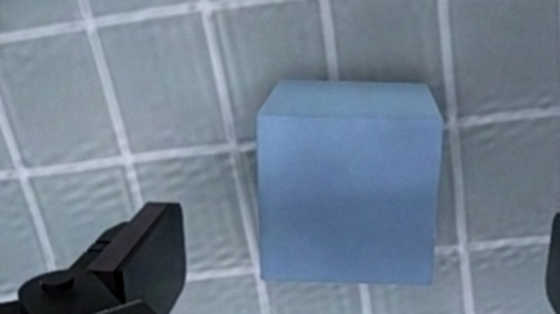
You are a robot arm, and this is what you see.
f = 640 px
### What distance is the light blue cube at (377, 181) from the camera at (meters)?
0.18 m

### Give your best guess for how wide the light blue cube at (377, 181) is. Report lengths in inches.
2 in

